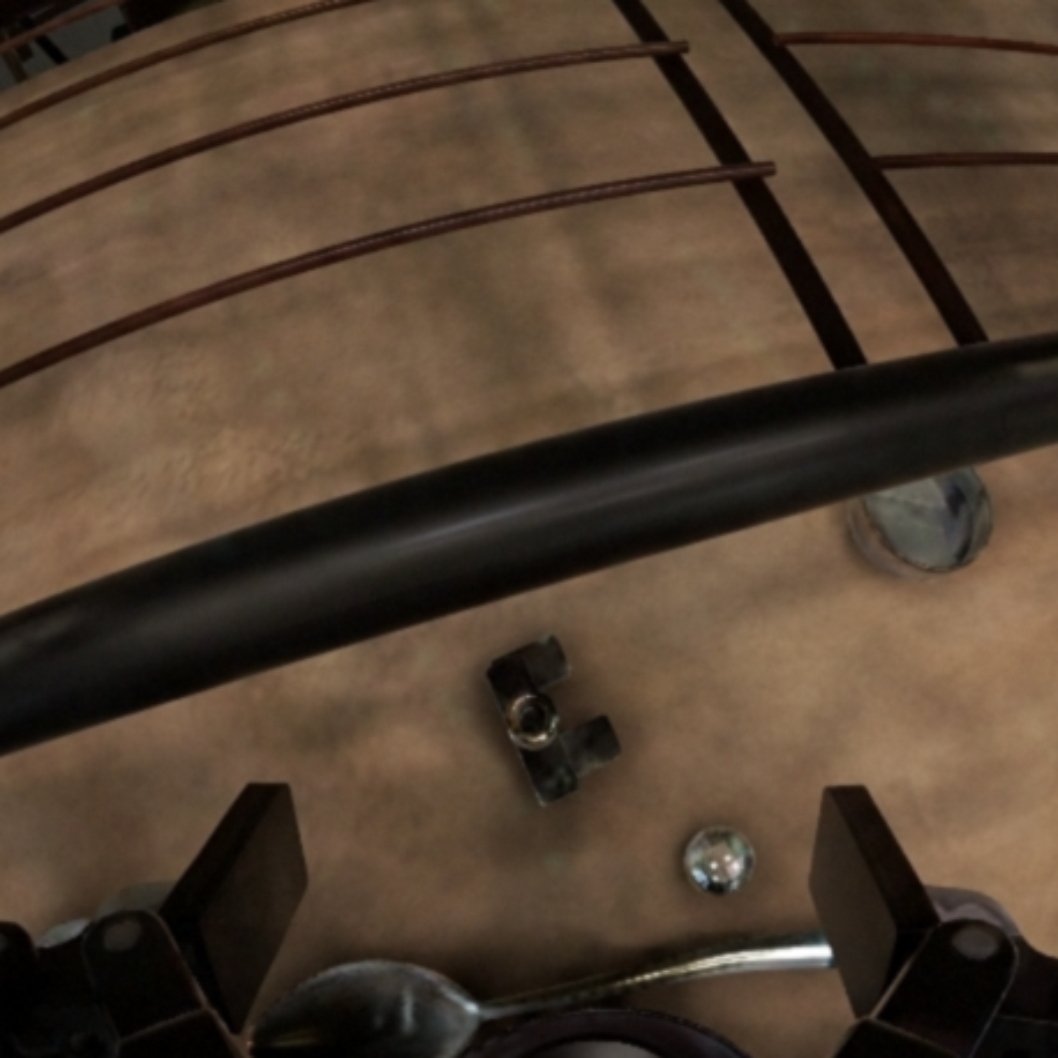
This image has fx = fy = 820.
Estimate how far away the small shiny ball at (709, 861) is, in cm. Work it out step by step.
Actual size ≈ 1.9 cm
Edges: (683, 861), (755, 861)
Size in the image = 755 − 683 = 72 px
Depth = focal length × actual size ÷ size in the image = 820 × 1.9 ÷ 72 = 21.6 cm
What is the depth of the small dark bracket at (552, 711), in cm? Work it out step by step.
Actual size ≈ 3.6 cm
Edges: (524, 647), (581, 776)
Size in the image = √((581 − 524)² + (776 − 647)²) = 141 px
Depth = focal length × actual size ÷ size in the image = 820 × 3.6 ÷ 141 = 20.9 cm
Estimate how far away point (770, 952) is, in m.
0.193
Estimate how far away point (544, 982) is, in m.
0.198
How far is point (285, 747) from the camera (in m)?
0.209
